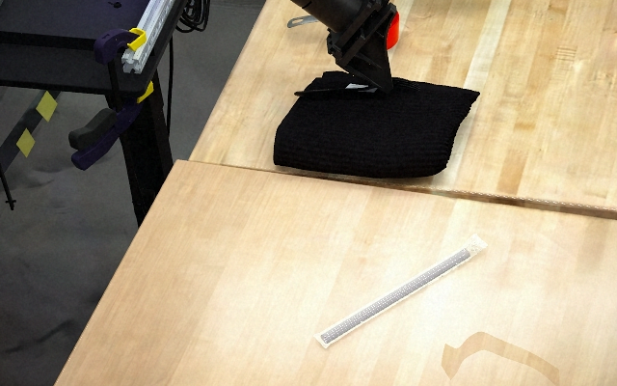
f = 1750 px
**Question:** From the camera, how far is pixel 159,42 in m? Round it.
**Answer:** 2.5

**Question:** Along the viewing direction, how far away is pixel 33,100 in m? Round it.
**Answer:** 3.9

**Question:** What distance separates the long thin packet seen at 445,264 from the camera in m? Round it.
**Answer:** 2.0

